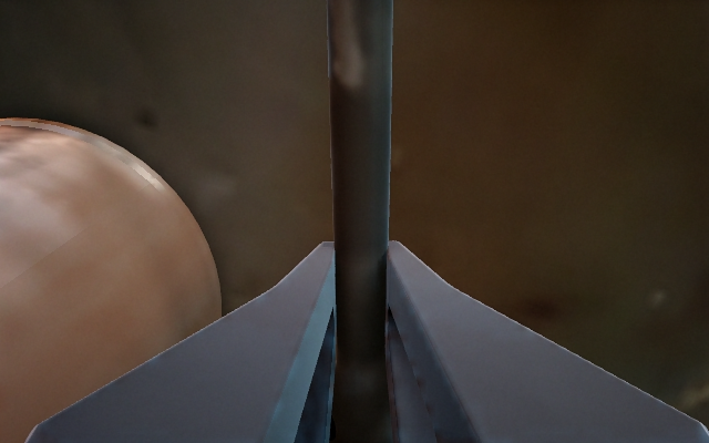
**What's the camera depth reading for the point at (x=22, y=382), in centimeters?**
9.3 centimeters.

**What's the camera depth reading for the point at (x=341, y=10), in centimeters?**
8.9 centimeters.

**What's the camera depth reading for the point at (x=388, y=253), in centimeters?**
10.3 centimeters.

**What's the camera depth reading for the point at (x=140, y=194), in centimeters?**
15.7 centimeters.

**What's the camera depth reading for the point at (x=34, y=148), in centimeters?**
14.5 centimeters.

